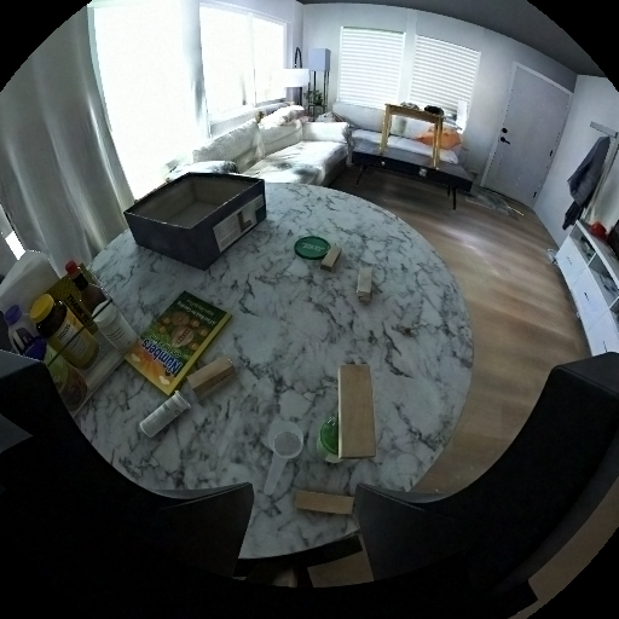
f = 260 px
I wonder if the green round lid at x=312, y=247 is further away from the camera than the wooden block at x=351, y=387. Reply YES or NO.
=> YES.
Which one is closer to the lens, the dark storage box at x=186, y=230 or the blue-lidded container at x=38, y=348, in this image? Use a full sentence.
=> When the dark storage box at x=186, y=230 and the blue-lidded container at x=38, y=348 are compared by distance to the camera, the closer is the blue-lidded container.
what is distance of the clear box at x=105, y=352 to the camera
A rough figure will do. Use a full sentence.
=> Looking through the camera, the clear box at x=105, y=352 is about 14 inches away.
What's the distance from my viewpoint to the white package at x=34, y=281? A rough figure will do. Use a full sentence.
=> The white package at x=34, y=281 is at a depth of 11 inches.
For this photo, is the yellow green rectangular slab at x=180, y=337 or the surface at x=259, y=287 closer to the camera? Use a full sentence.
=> Comparing how far the yellow green rectangular slab at x=180, y=337 and the surface at x=259, y=287 are from the camera, the nearer is the yellow green rectangular slab at x=180, y=337.
